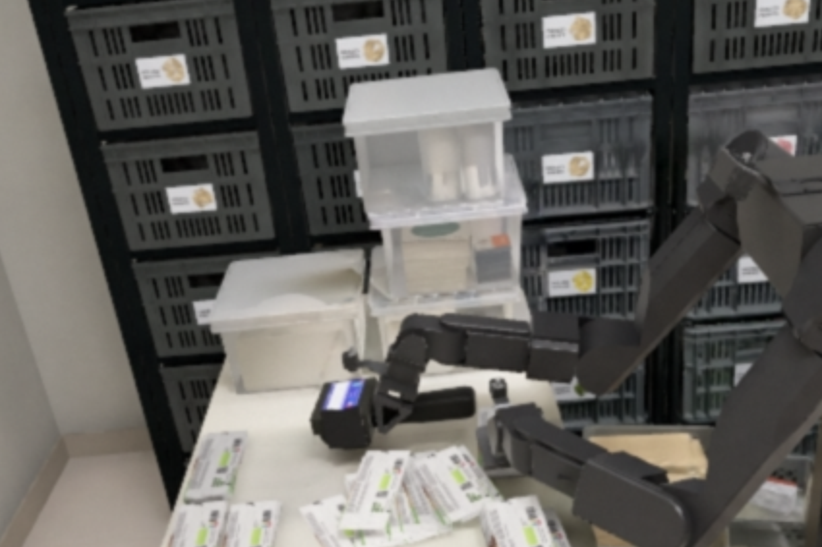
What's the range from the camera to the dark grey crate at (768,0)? It's roughly 2.11 m from the lens.
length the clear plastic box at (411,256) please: Somewhere around 0.25 m.
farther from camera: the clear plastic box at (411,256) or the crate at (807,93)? The crate, it's more distant.
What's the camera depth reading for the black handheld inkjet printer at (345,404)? It's roughly 1.74 m from the lens.
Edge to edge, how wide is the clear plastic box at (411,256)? Around 0.14 m across.
